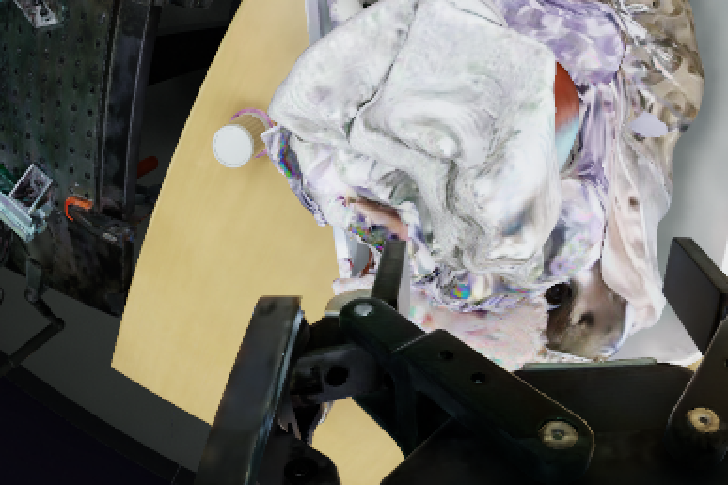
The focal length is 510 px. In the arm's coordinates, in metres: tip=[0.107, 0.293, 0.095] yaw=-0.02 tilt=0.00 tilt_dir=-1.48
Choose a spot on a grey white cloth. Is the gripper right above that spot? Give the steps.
Grey white cloth: pixel (405, 106)
Going straight down, the gripper lands at: (515, 184)
Offset right in the image: about -0.051 m
Offset up in the image: about 0.034 m
Image right, in the arm's axes = (cos(yaw), sin(yaw)) = (cos(-0.02), sin(-0.02)) = (1.000, -0.020)
Image up, in the arm's axes = (-sin(yaw), cos(yaw)) = (0.020, 1.000)
Move = offset right * image right + offset up * image up = -0.051 * (1.000, -0.020) + 0.034 * (0.020, 1.000) = (-0.050, 0.035) m
New position = tip + move = (0.107, 0.293) + (-0.050, 0.035) = (0.057, 0.328) m
Length of the move = sqrt((-0.050)^2 + 0.035^2) = 0.061 m
Lined up (within 0.02 m)? 0.061 >= 0.02, so no
